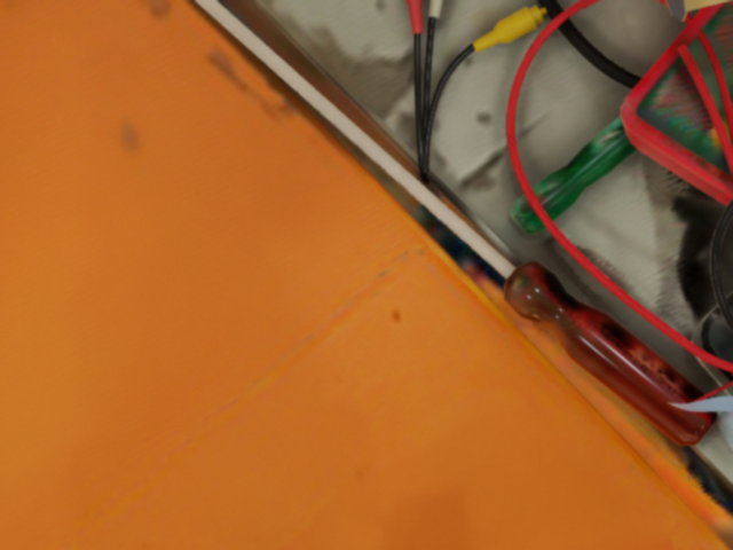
<question>depth from camera for the black cable at (596, 54)
Round it.</question>
<answer>about 0.87 m</answer>
<question>Camera-to-red handled screwdriver at (533, 289) range? Round it.</question>
<answer>about 0.85 m</answer>
<question>In this picture, how far from the camera is the green rod at (561, 181)? Round it.</question>
<answer>about 0.86 m</answer>
<question>How far from the pale blue flat ribbon at (723, 401) is the red handled screwdriver at (533, 289)? Round it.</question>
<answer>about 0.10 m</answer>
<question>how far apart the red multimeter at (677, 116) and the green rod at (561, 181)
Round it.</question>
<answer>about 0.06 m</answer>
